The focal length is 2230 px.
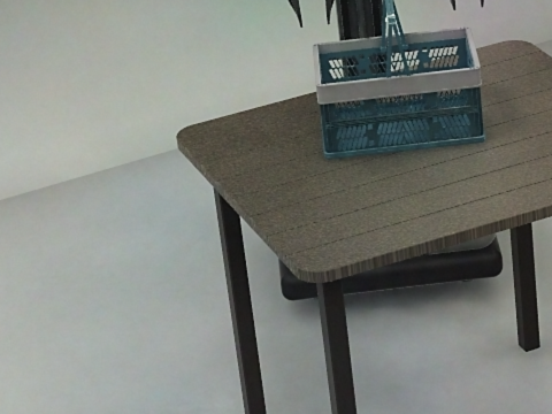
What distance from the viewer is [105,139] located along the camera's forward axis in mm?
5883

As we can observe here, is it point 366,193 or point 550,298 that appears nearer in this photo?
point 366,193

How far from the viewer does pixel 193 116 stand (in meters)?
5.95

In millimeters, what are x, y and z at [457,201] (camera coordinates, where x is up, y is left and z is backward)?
(9, -315, -3874)

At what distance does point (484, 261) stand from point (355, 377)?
41.5cm

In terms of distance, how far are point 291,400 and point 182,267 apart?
68.1 cm

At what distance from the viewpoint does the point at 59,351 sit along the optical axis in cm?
491.0

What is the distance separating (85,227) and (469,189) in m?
1.73

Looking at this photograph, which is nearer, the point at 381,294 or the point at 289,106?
the point at 289,106

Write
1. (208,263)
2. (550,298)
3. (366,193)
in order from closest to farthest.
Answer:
(366,193) < (550,298) < (208,263)

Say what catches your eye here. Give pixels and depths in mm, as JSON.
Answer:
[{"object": "blue crate", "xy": [423, 129], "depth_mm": 4064}]

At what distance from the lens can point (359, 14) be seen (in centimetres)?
488.6

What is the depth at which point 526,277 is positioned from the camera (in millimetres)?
4607

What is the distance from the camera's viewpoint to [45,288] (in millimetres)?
5180

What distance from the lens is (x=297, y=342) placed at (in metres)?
4.83

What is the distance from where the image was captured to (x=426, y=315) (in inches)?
191.69

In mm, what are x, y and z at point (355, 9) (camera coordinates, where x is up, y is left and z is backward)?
(434, -176, -4896)

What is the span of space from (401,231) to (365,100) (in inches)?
13.30
